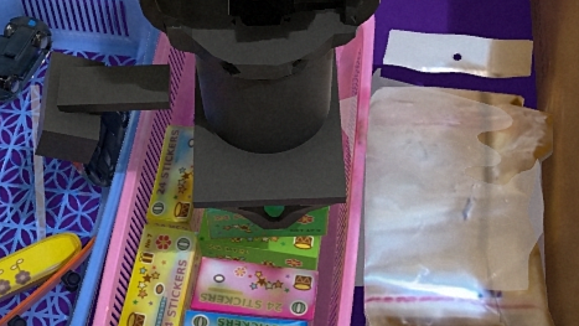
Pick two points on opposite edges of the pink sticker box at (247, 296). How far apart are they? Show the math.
True span: about 6.6 cm
Opposite edges: (193, 289), (314, 305)
Apparent span = sqrt((314 - 193)^2 + (305 - 289)^2) = 122 px
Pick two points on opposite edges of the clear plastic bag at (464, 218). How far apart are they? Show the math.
True span: about 10.0 cm
Opposite edges: (361, 210), (542, 225)
Apparent span = sqrt((542 - 361)^2 + (225 - 210)^2) = 182 px
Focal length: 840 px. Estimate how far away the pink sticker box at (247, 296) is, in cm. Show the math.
Distance = focal length * true span / apparent span = 840 * 6.6 / 122 = 45.4 cm
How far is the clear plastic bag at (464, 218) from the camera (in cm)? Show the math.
Distance = focal length * true span / apparent span = 840 * 10.0 / 182 = 46.2 cm
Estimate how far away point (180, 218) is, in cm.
47.5
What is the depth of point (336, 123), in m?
0.371
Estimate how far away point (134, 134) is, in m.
0.492
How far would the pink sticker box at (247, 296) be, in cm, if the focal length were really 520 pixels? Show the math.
Distance = focal length * true span / apparent span = 520 * 6.6 / 122 = 28.1 cm
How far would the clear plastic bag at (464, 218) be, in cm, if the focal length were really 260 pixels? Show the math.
Distance = focal length * true span / apparent span = 260 * 10.0 / 182 = 14.3 cm
